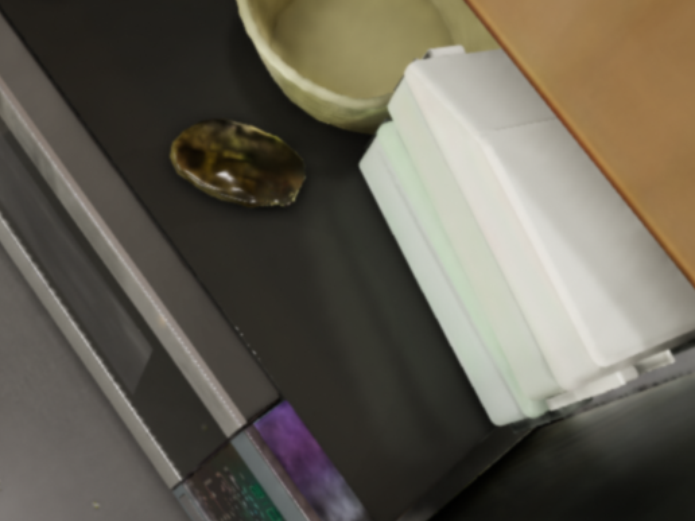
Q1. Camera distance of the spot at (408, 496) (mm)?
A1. 451 mm

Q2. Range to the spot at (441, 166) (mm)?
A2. 435 mm

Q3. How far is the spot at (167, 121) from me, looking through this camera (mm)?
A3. 493 mm

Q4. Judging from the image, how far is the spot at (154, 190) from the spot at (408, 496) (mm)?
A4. 243 mm

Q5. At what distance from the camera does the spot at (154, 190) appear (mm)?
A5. 471 mm

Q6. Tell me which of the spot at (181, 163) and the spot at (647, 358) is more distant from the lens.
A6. the spot at (181, 163)

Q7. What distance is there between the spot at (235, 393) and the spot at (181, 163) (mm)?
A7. 149 mm

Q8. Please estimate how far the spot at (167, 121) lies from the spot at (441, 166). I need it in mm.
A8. 186 mm

